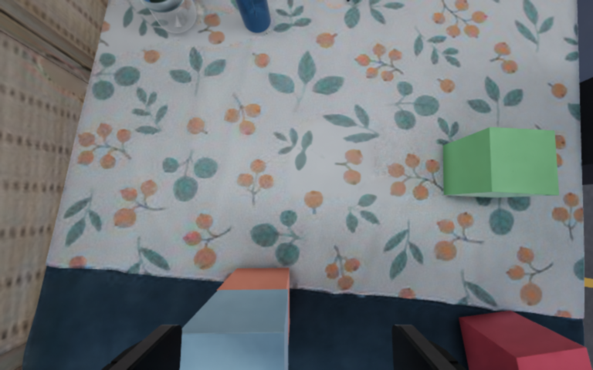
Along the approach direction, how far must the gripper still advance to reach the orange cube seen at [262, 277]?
14.9 cm.

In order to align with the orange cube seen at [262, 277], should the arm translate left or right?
Left.

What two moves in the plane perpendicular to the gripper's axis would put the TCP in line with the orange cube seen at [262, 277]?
3.6 cm to the left; 2.4 cm down.

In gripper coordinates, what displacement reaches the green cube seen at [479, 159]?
20.9 cm to the right; 11.1 cm up; 12.9 cm forward.

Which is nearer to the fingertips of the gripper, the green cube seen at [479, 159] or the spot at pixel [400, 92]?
The green cube seen at [479, 159].

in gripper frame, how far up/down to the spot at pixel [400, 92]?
22.3 cm up.

